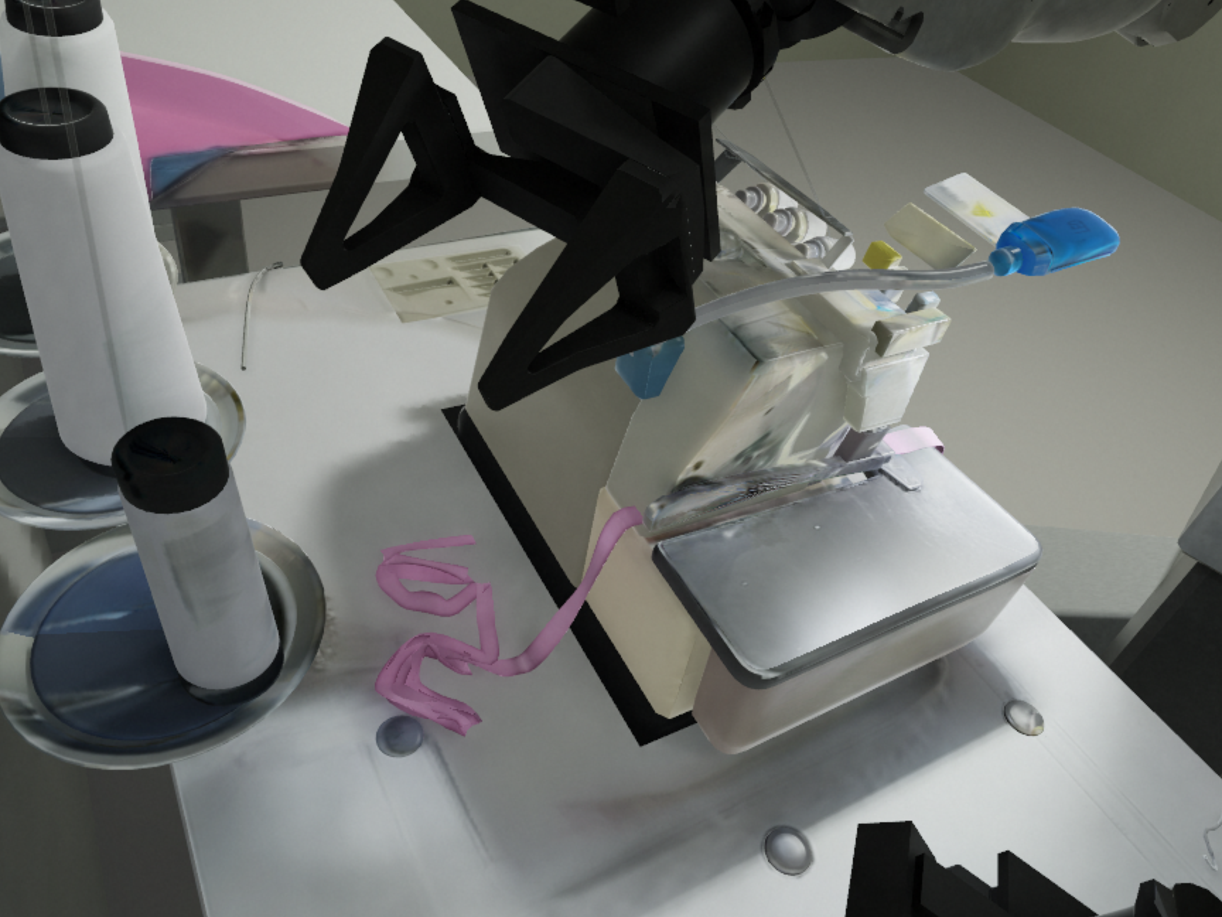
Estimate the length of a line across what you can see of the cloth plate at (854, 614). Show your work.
Physical size ≈ 11.6 cm
Edges: (817, 495), (886, 683)
Apparent size = √((886 - 817)² + (683 - 495)²) = 200 px
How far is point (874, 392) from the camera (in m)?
0.484
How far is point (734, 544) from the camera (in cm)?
50.8
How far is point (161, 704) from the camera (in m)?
0.396
